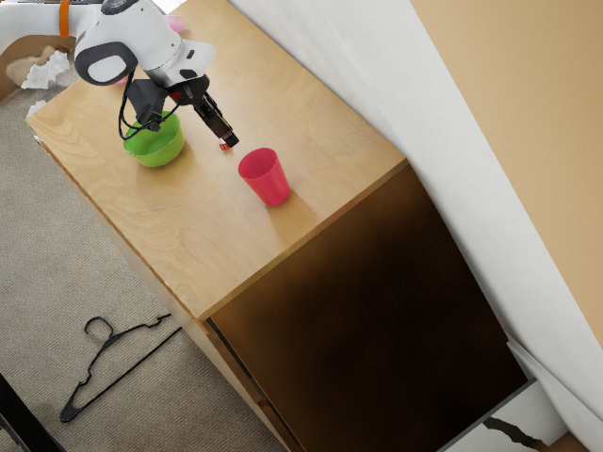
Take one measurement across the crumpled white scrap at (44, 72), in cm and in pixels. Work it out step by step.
True span ≈ 14.2 cm
Edges: (28, 87), (66, 53)
Apparent span = √((66 − 28)² + (87 − 53)²) = 51 px
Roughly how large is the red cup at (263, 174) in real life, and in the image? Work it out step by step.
True span ≈ 10.7 cm
Edges: (251, 151), (278, 204)
Apparent span = √((278 − 251)² + (204 − 151)²) = 59 px
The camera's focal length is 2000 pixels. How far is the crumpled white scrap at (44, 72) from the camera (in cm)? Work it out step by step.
Depth = focal length × true span / apparent span = 2000 × 14.2 / 51 = 556.9 cm
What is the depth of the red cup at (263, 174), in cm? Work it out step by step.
Depth = focal length × true span / apparent span = 2000 × 10.7 / 59 = 362.7 cm
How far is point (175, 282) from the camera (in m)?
3.60
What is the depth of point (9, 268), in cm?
505.0
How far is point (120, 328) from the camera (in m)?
4.75
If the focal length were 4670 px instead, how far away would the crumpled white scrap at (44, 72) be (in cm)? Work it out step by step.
Depth = focal length × true span / apparent span = 4670 × 14.2 / 51 = 1300.3 cm
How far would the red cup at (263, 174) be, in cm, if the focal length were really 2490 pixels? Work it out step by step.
Depth = focal length × true span / apparent span = 2490 × 10.7 / 59 = 451.6 cm
